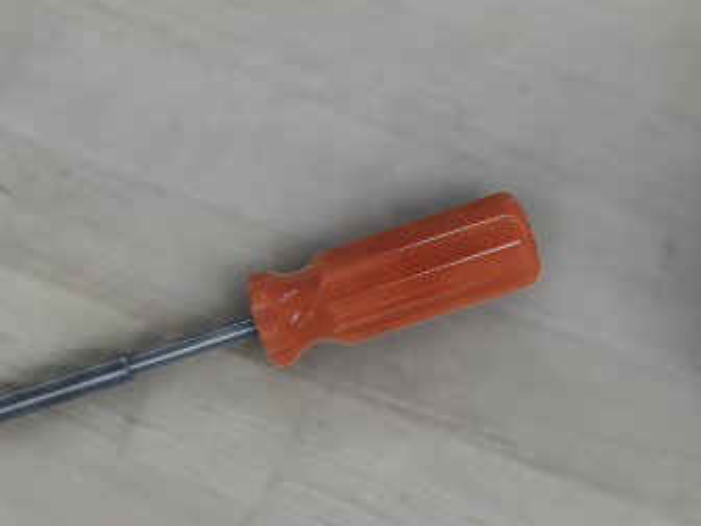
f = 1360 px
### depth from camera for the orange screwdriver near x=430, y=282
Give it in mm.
around 402 mm

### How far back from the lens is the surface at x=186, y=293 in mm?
around 435 mm

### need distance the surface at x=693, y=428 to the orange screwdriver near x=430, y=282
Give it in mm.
around 96 mm

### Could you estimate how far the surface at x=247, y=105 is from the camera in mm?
around 444 mm

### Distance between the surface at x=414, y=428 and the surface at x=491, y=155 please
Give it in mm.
around 90 mm

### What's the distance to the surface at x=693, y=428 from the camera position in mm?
around 426 mm

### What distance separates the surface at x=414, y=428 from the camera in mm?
around 428 mm

